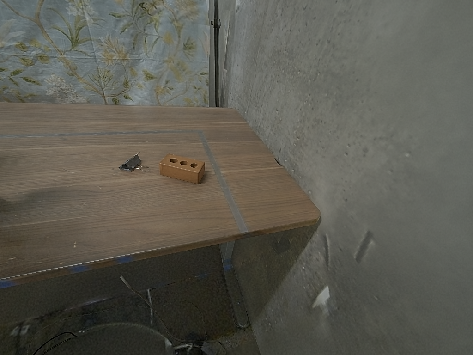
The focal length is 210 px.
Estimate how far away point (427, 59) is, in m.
0.309
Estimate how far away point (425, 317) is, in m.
0.338
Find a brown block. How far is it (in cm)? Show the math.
Location: (166, 167)
Endpoints: (159, 162), (204, 173)
Size in pixels = sqrt((204 - 159)**2 + (173 - 162)**2) = 46 px
True size ~ 12.0 cm
Distance from the camera = focal length * true size / size in pixels = 210 * 12.0 / 46 = 54.8 cm
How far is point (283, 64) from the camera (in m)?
0.642
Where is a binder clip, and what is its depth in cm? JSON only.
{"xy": [134, 162], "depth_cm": 56.8}
